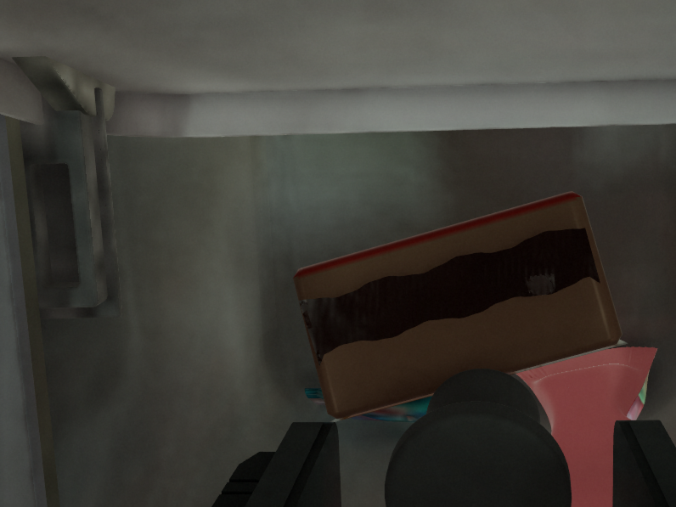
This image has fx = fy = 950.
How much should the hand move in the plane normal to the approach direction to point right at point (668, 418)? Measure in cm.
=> right by 5.6 centimeters and down by 3.4 centimeters
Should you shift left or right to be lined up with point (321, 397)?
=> left
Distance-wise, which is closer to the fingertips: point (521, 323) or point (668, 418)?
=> point (521, 323)
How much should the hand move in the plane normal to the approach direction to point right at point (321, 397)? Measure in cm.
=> left by 4.6 centimeters and down by 3.1 centimeters
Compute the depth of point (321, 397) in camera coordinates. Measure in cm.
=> 28.4 centimeters
